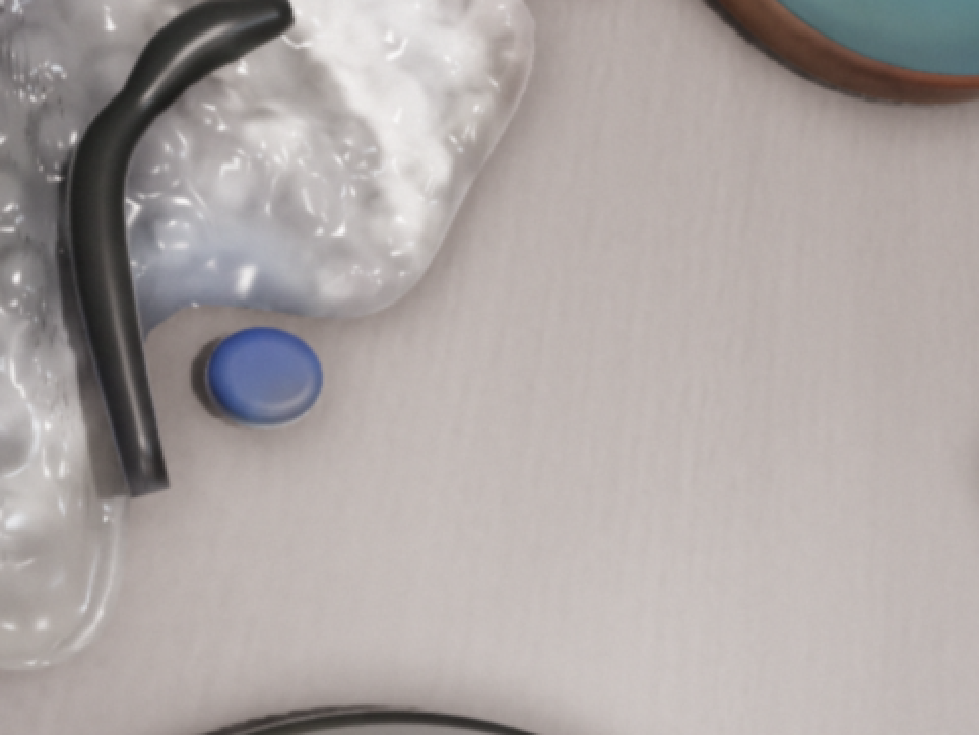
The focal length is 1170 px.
1. How far should the jaws open to grab the blue cap?
14 millimeters
2. Tell me how far it is between the black curved rod at (135, 112) and the blue cap at (252, 368).
33 millimeters
